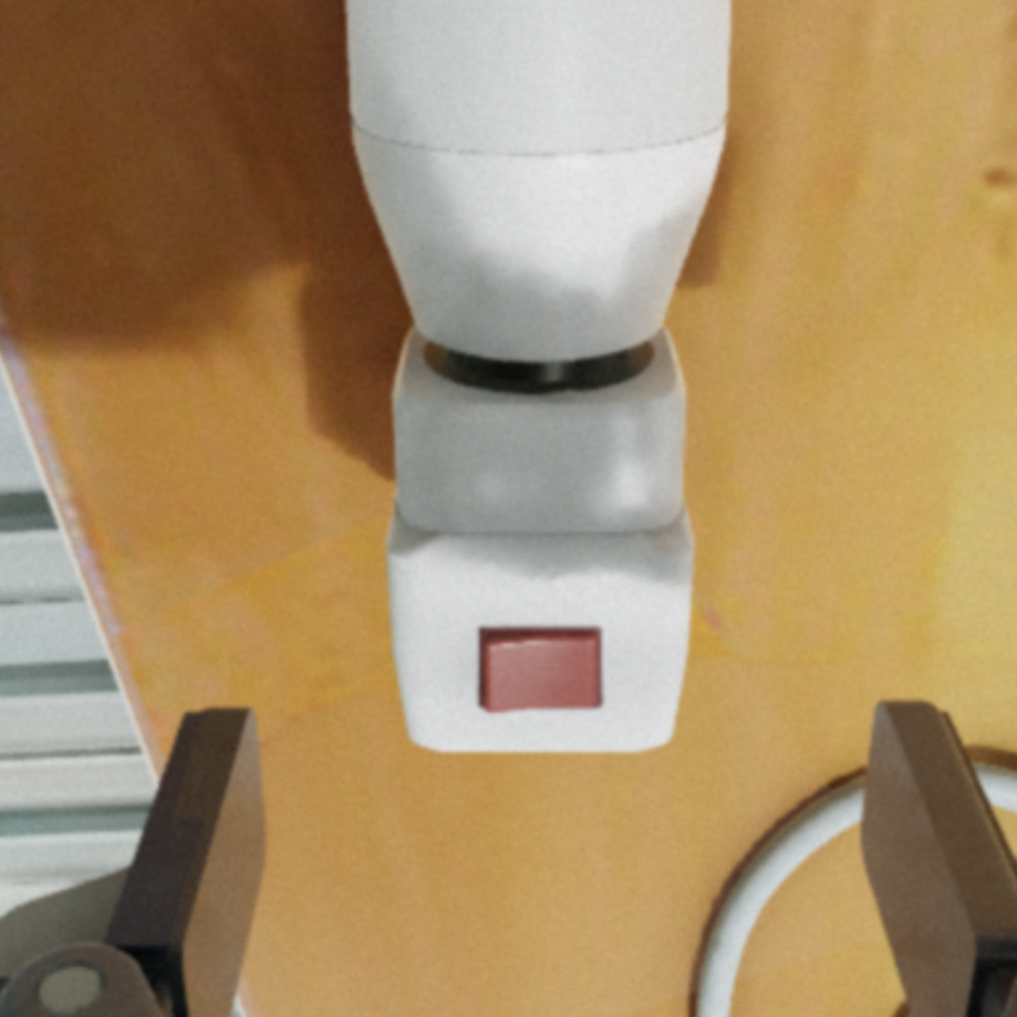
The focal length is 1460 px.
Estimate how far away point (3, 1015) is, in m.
0.115
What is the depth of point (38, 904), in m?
0.133
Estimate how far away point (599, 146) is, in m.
0.166
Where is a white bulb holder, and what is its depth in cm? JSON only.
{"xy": [483, 636], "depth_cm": 19.2}
